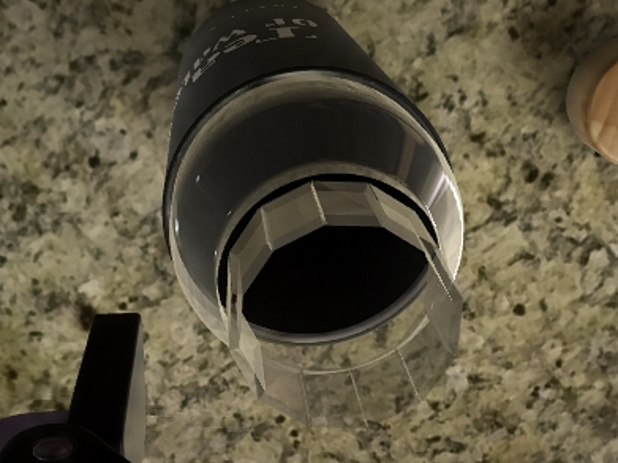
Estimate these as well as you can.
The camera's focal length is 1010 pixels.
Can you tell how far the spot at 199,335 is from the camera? 432 millimetres.
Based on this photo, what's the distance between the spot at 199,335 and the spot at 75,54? 130 millimetres.
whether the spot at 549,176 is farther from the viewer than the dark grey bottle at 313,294 Yes.
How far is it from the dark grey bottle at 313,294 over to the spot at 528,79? 172 millimetres.
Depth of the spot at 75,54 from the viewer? 387 millimetres.
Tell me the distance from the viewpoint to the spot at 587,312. 446 millimetres.
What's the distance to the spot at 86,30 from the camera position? 385 millimetres.
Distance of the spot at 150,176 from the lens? 407 millimetres.
